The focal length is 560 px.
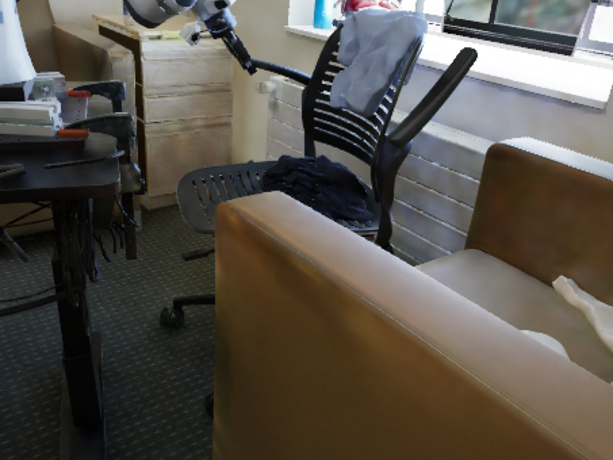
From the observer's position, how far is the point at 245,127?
100.31 inches

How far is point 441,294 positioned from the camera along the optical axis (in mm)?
631

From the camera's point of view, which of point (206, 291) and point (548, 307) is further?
point (206, 291)

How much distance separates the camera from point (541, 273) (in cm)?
117.6

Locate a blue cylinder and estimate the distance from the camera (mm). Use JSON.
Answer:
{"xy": [326, 18], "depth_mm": 2094}

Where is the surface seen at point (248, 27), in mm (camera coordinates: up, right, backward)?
(847, -244, -2360)

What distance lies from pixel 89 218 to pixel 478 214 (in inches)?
33.15

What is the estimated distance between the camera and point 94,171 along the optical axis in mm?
756

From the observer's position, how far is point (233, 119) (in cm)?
262.0

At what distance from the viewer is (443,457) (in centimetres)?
54.9

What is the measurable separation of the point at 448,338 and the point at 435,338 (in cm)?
1.3

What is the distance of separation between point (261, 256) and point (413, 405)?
0.292 m

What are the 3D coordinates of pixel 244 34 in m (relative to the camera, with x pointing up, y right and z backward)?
(0.831, -0.265, -2.396)

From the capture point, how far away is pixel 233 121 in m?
2.623

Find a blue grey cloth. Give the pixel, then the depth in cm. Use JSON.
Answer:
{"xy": [370, 80], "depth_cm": 125.8}

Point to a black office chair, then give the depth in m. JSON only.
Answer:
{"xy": [386, 168], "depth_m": 1.153}

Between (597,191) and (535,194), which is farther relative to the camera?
(535,194)

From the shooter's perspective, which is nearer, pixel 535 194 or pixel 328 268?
pixel 328 268

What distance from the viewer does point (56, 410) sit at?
132.9cm

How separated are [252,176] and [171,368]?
55.7cm
